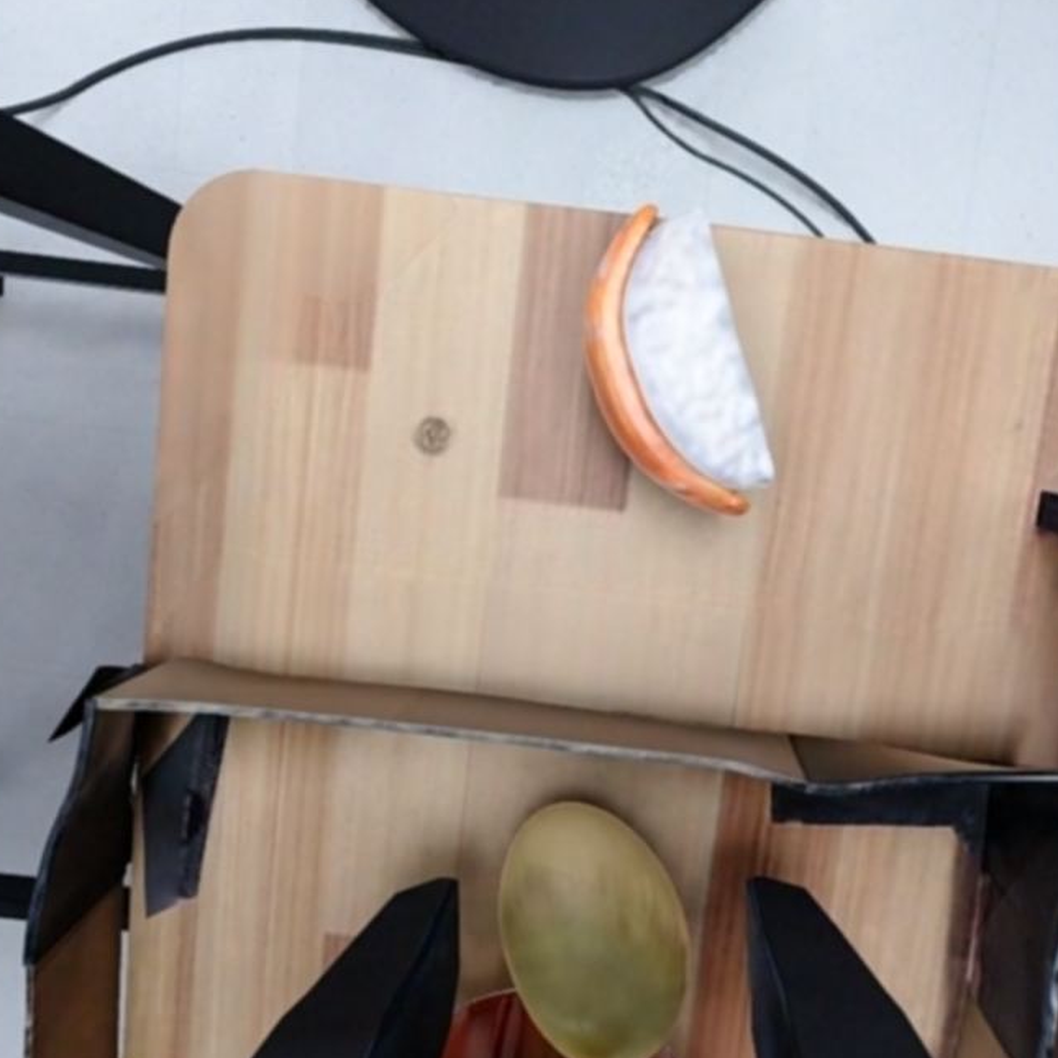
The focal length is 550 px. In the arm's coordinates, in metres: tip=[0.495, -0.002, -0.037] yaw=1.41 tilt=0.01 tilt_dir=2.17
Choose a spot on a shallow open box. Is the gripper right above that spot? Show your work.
Shallow open box: pixel (1035, 840)
Where the gripper would land: (599, 846)
Offset right in the picture ≈ 0.091 m
Offset up in the picture ≈ 0.012 m
Picture right, in the arm's axes = (cos(yaw), sin(yaw)) = (cos(1.41), sin(1.41)) = (0.160, 0.987)
Picture up, in the arm's axes = (-sin(yaw), cos(yaw)) = (-0.987, 0.160)
Move = offset right * picture right + offset up * picture up = 0.091 * (0.160, 0.987) + 0.012 * (-0.987, 0.160) = (0.003, 0.092) m
New position = tip + move = (0.495, -0.002) + (0.003, 0.092) = (0.498, 0.090) m
Distance to move = sqrt(0.003^2 + 0.092^2) = 0.092 m
Lined up (within 0.02 m)? 0.092 >= 0.02, so no
